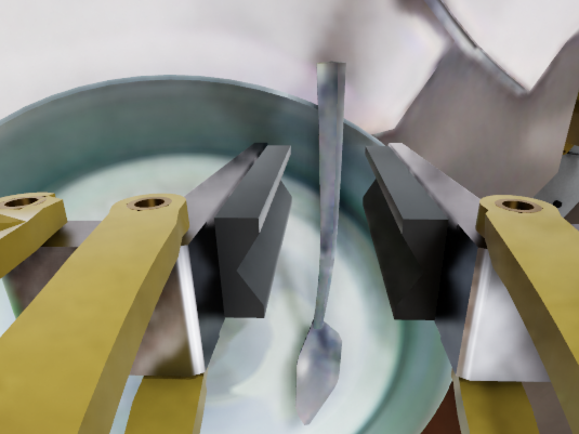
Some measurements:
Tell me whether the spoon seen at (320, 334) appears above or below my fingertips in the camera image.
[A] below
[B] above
[A]
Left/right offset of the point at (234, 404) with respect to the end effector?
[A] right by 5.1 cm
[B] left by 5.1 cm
[B]
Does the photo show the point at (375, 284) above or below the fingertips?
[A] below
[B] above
[A]
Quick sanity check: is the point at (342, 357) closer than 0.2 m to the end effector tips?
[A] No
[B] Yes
[B]
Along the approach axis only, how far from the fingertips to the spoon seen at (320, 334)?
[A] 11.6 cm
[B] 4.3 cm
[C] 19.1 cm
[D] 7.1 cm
[B]
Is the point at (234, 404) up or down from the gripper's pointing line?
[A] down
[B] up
[A]
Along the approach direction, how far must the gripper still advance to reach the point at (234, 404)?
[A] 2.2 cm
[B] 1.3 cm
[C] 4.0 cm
[C]
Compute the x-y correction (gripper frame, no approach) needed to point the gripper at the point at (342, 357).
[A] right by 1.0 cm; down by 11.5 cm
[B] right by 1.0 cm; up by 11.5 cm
[A]
